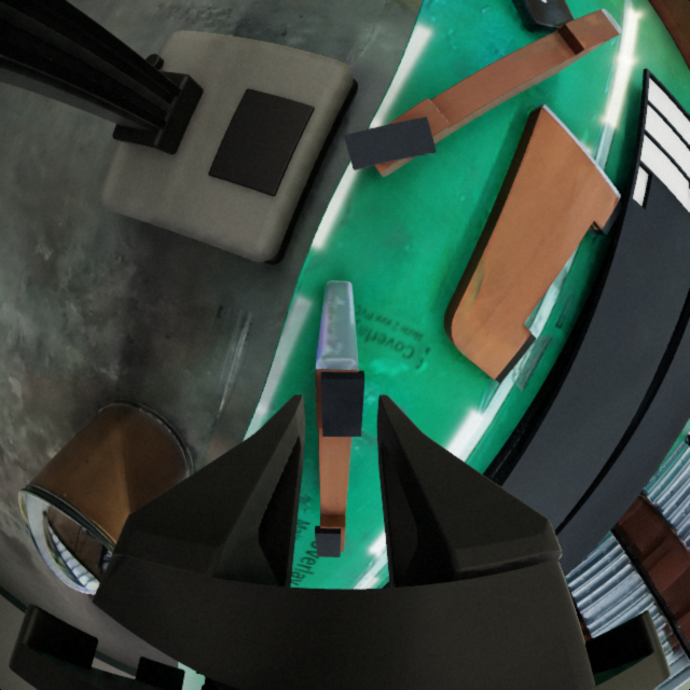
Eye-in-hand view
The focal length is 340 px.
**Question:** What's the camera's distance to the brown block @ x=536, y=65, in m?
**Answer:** about 0.097 m

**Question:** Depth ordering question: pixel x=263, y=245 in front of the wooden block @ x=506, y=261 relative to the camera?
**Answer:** no

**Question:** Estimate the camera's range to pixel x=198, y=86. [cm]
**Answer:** about 48.3 cm

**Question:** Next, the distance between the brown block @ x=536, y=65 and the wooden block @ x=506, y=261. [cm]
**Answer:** about 10.7 cm

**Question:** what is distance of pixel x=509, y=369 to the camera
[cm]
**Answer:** about 18.7 cm

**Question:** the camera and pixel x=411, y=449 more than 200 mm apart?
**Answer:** no

